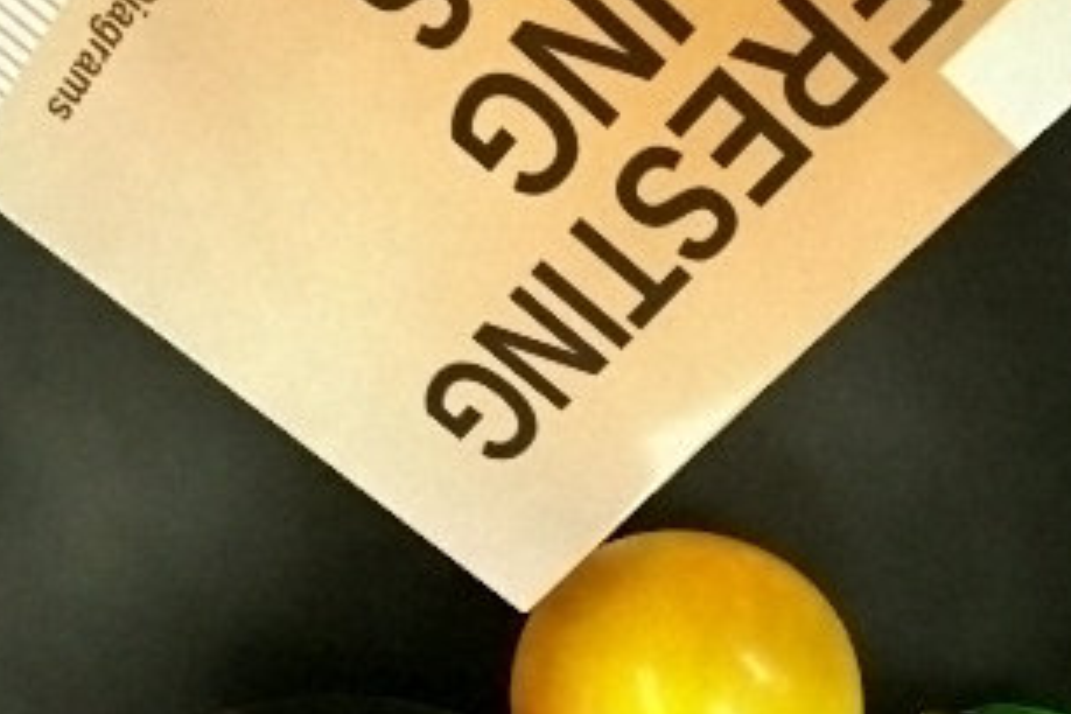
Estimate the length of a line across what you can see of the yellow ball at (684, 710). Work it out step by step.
Actual span ~ 6.9 cm
Opposite edges: (511, 710), (861, 710)
Apparent span = 861 - 511 = 350 px
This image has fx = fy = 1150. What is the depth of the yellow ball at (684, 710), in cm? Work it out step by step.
Depth = focal length * actual span / apparent span = 1150 * 6.9 / 350 = 22.7 cm
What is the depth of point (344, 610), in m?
0.280
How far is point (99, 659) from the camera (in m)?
0.295
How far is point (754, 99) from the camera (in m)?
0.178
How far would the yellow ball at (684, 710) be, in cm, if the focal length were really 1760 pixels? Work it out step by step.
Depth = focal length * actual span / apparent span = 1760 * 6.9 / 350 = 34.7 cm
